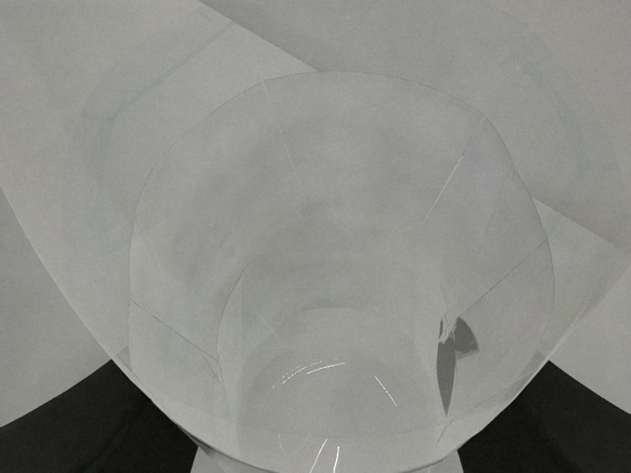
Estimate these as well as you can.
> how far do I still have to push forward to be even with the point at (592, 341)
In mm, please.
The point at (592, 341) is 108 millimeters ahead.
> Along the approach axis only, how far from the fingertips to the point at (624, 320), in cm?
12.2 centimeters along the approach axis.
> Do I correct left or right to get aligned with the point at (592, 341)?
My answer: right.
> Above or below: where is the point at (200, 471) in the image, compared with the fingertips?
In the image, the point at (200, 471) is below the fingertips.
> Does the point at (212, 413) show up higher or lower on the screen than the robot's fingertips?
The point at (212, 413) is lower in the picture.
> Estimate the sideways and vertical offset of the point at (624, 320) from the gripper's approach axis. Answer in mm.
It's 145 millimeters right and 82 millimeters down in the gripper's frame.
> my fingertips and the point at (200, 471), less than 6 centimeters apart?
no
